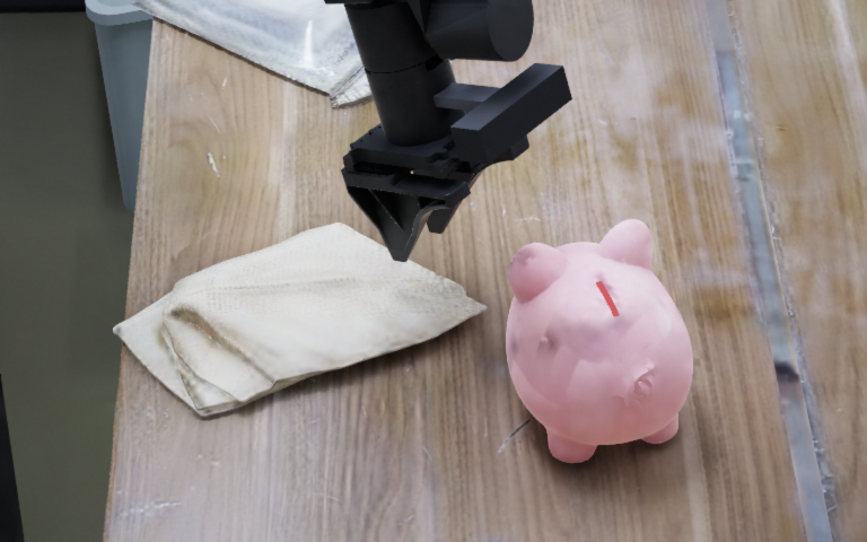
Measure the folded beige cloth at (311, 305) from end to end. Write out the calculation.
Physical size: about 21.1 cm
Opposite edges: (143, 365), (421, 266)
Size in the image = sqrt((421 - 143)^2 + (365 - 266)^2) = 295 px
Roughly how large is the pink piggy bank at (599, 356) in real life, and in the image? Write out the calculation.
Physical size: about 13.9 cm
Opposite edges: (572, 242), (621, 443)
Size in the image = sqrt((621 - 572)^2 + (443 - 242)^2) = 207 px
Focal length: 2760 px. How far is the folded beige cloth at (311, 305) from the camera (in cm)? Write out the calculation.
Distance from the camera = focal length * physical size / size in the image = 2760 * 21.1 / 295 = 197.4 cm
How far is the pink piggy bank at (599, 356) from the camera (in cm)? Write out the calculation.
Distance from the camera = focal length * physical size / size in the image = 2760 * 13.9 / 207 = 185.3 cm
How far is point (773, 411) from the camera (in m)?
1.88
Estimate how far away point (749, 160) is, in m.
2.08
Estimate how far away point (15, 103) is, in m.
3.53
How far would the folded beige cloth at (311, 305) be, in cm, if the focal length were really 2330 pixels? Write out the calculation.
Distance from the camera = focal length * physical size / size in the image = 2330 * 21.1 / 295 = 166.7 cm
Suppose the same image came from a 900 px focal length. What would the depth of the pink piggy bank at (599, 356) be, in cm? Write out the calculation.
Distance from the camera = focal length * physical size / size in the image = 900 * 13.9 / 207 = 60.4 cm
